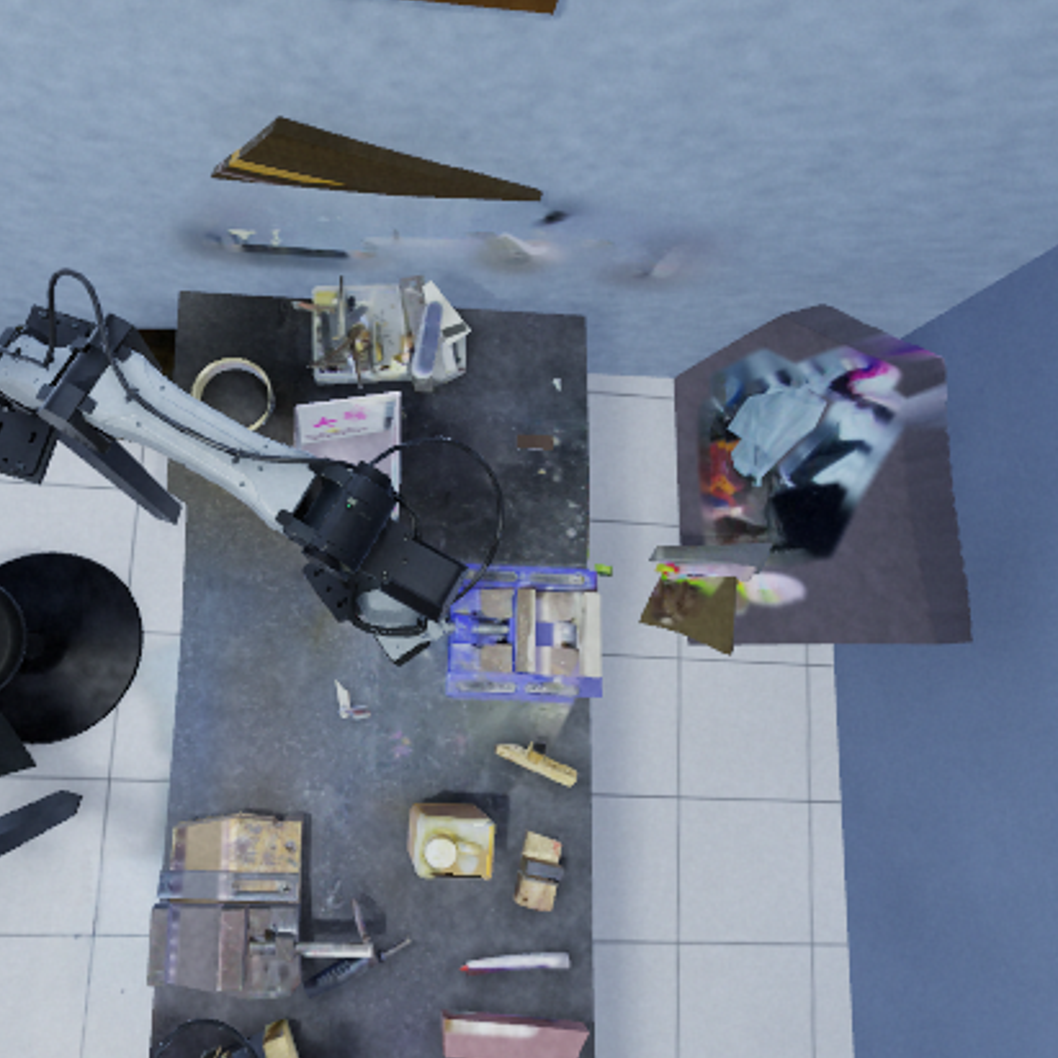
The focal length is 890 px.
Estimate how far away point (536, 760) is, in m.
1.050
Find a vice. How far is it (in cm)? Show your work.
Pixel: (196, 943)
Opposite edges: (149, 934), (297, 934)
Apparent span = 297 − 149 = 148 px
True span ≈ 15.3 cm
Depth = focal length × true span / apparent span = 890 × 15.3 / 148 = 92.0 cm
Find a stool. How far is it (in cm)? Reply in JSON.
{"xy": [16, 637], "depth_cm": 140.2}
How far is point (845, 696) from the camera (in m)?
1.978
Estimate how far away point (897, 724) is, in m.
1.792
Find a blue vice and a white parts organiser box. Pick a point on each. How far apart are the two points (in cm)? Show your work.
Blue vice: at (480, 657), depth ≈ 106.6 cm
White parts organiser box: at (384, 297), depth ≈ 112.3 cm
Gap across the image ≈ 46.5 cm
Depth gap = 112.3 − 106.6 = 5.7 cm
Total distance = √(gap across the image² + depth gap²) = √(46.5² + 5.7²) = 46.8 cm
